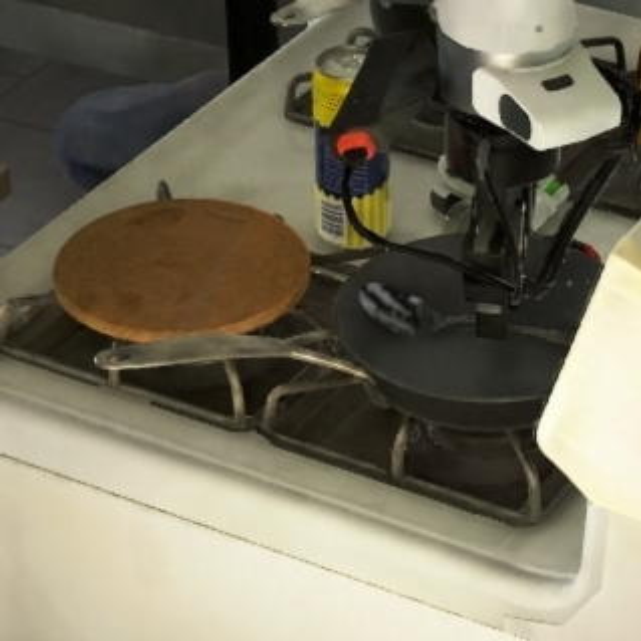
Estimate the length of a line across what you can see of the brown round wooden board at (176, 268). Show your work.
Actual size: about 18.2 cm
Opposite edges: (52, 277), (311, 260)
Size in the image = sqrt((311 - 52)^2 + (277 - 260)^2) = 260 px
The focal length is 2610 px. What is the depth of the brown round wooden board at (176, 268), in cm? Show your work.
Distance from the camera = focal length * actual size / size in the image = 2610 * 18.2 / 260 = 182.7 cm
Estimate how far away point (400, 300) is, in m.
1.802
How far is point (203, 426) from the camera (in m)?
1.773
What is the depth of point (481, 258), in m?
1.673
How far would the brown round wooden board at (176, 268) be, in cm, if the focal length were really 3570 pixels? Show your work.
Distance from the camera = focal length * actual size / size in the image = 3570 * 18.2 / 260 = 249.9 cm
